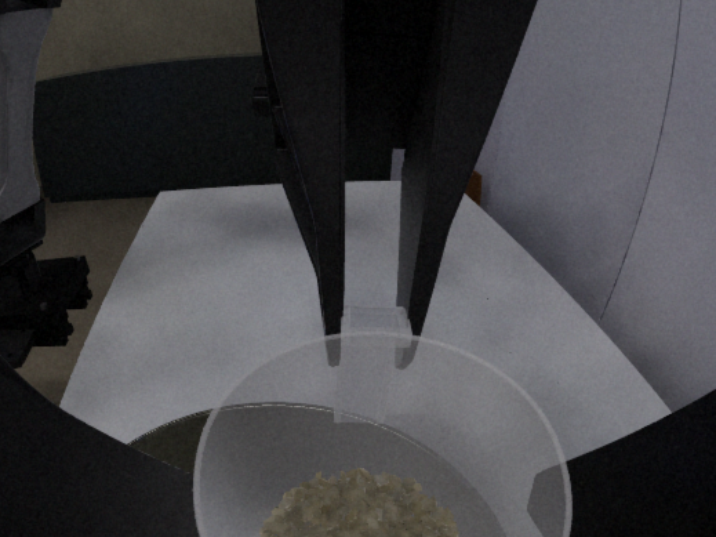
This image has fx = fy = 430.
Prompt: Estimate how far the point at column 673, row 50 lies from the translucent container at column 404, row 501 in the physical scene. Use centimeters. Format: JSON
Response: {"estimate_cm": 52.0}

Prompt: Estimate how far the point at column 340, row 528 lies from the point at column 410, row 499 in the physical scene. Use centimeters. Format: JSON
Response: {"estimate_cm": 2.3}

Prompt: Estimate how far the point at column 51, row 316 lies from the point at column 596, row 6 in the physical scene. Use centimeters. Format: JSON
Response: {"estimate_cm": 77.7}

Prompt: Estimate how far the point at column 570, row 145 lies from the point at column 432, row 249 in the physical scene. Use centimeters. Format: JSON
Response: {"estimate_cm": 59.2}

